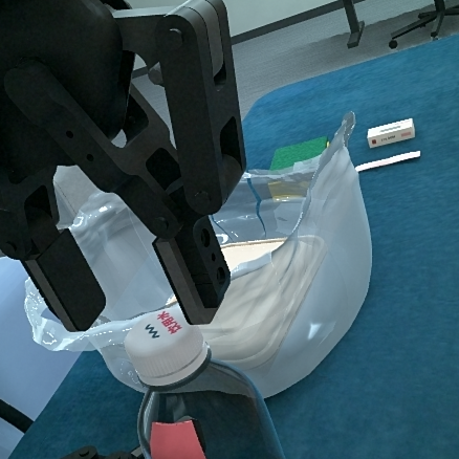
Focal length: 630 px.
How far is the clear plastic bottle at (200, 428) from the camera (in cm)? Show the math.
True span: about 5.5 cm
Edges: (143, 455), (262, 399)
Apparent span = sqrt((262 - 143)^2 + (455 - 399)^2) = 132 px
Distance = focal length * true span / apparent span = 630 * 5.5 / 132 = 26.2 cm
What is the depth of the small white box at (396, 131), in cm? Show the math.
True span: about 5.7 cm
Edges: (367, 139), (413, 127)
Apparent span = sqrt((413 - 367)^2 + (139 - 127)^2) = 48 px
Distance = focal length * true span / apparent span = 630 * 5.7 / 48 = 74.8 cm
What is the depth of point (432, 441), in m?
0.377
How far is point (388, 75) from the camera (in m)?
1.049
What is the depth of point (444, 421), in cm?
38.6
